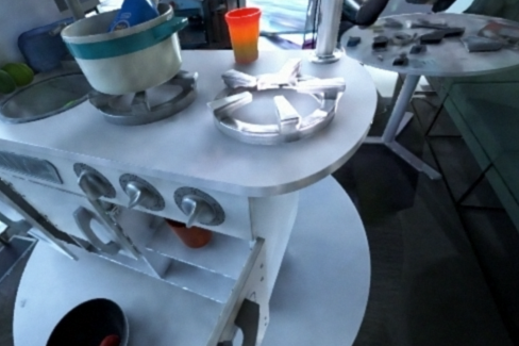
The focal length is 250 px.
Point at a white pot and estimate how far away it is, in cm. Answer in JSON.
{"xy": [99, 52], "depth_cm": 24.6}
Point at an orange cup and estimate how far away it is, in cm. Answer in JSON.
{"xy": [249, 43], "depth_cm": 34.7}
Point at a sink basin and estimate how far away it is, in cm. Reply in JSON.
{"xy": [51, 93], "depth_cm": 44.3}
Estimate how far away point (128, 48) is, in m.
0.246
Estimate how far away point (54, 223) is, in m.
0.544
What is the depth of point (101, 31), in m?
0.317
